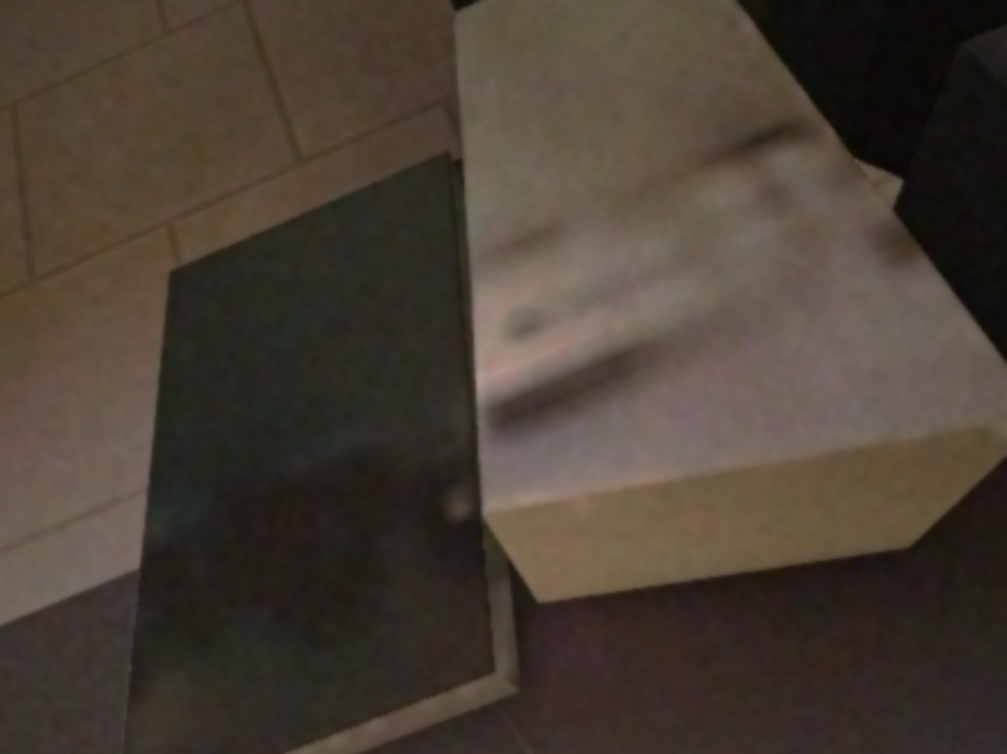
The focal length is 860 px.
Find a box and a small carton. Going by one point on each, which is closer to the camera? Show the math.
Box: at (297, 564), depth ~ 19.1 cm
Small carton: at (821, 417), depth ~ 13.4 cm
Comparison: 13.4 < 19.1
Answer: small carton
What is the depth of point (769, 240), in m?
0.150
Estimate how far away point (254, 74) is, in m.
1.074
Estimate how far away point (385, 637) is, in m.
0.179
